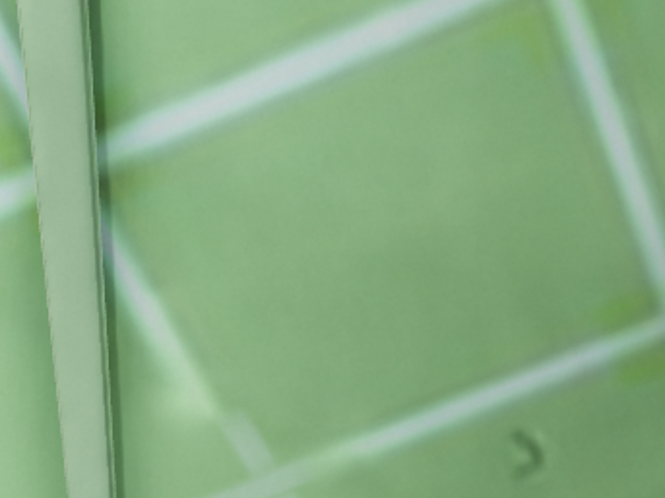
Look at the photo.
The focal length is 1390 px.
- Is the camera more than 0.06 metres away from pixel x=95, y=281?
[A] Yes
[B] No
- A
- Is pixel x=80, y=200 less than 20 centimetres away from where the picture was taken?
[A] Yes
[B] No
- A
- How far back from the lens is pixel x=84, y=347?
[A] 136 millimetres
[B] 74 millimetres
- A
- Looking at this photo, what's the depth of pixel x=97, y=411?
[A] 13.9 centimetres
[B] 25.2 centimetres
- A
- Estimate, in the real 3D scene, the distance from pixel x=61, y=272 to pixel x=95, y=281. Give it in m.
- 0.003 metres.
